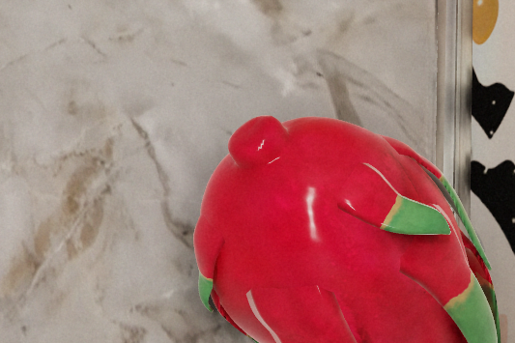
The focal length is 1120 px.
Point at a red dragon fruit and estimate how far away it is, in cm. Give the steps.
Position in the image: (349, 296)
Endpoints: (204, 193), (500, 338)
Apparent size = √((500 − 204)² + (338 − 193)²) = 330 px
Physical size ≈ 11.9 cm
Distance = focal length × physical size ÷ apparent size = 1120 × 11.9 ÷ 330 = 40.4 cm
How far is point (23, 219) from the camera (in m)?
0.407
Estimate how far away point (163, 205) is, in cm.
43.9
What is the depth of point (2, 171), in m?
0.405
